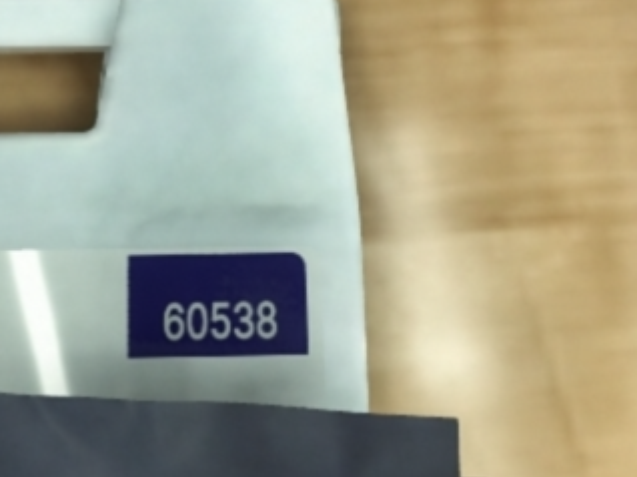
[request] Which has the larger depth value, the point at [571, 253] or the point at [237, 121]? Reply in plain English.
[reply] Ranking the point at [571, 253] and the point at [237, 121] by depth, the farther comes out as the point at [571, 253].
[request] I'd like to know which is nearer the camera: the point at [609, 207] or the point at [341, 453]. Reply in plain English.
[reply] Checking the point at [609, 207] against the point at [341, 453], the one with less depth is the point at [341, 453].
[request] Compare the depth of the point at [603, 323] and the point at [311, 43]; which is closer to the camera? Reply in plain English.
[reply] Of the point at [603, 323] and the point at [311, 43], the one in front from the camera's view is the point at [311, 43].
